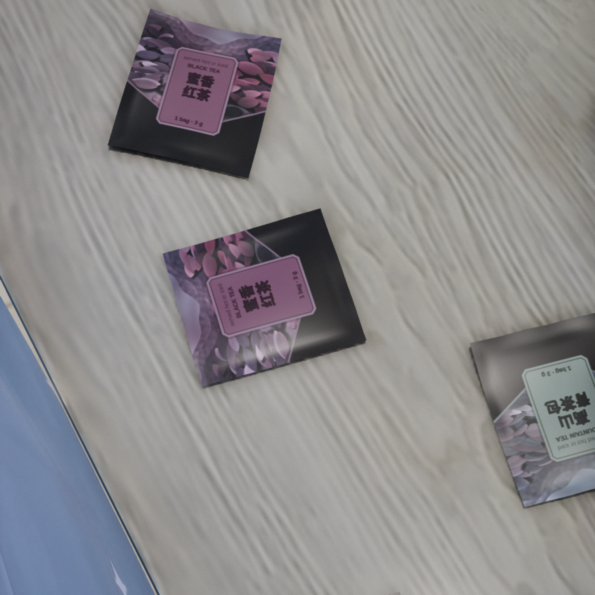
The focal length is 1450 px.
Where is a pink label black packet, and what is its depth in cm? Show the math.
Position in the image: (255, 309)
Endpoints: (182, 320), (343, 274)
Apparent size = √((343 - 182)² + (320 - 274)²) = 167 px
True size ≈ 8.9 cm
Depth = focal length · true size / apparent size = 1450 · 8.9 / 167 = 77.3 cm
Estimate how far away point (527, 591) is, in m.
0.711
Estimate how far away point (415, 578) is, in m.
0.712
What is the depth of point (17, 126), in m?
0.802
